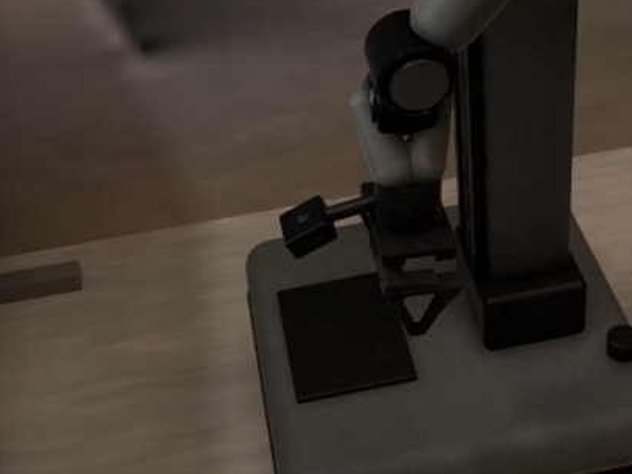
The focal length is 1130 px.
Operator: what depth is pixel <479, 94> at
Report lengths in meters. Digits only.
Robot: 1.19
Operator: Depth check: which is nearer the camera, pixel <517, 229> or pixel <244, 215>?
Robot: pixel <517, 229>
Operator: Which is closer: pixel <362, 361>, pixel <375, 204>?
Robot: pixel <375, 204>
